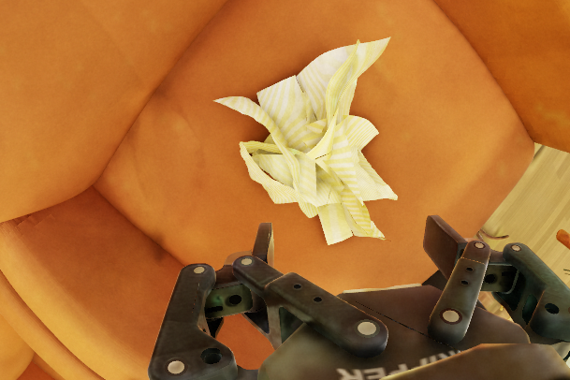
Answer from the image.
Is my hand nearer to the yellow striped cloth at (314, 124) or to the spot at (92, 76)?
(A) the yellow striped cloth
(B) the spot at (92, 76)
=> (A)
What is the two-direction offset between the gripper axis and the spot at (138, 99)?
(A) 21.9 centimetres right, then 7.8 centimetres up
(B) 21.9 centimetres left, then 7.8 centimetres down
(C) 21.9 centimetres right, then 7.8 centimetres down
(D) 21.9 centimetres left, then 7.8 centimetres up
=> (D)
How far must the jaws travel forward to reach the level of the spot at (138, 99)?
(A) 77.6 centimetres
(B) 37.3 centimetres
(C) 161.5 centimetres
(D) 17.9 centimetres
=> (D)
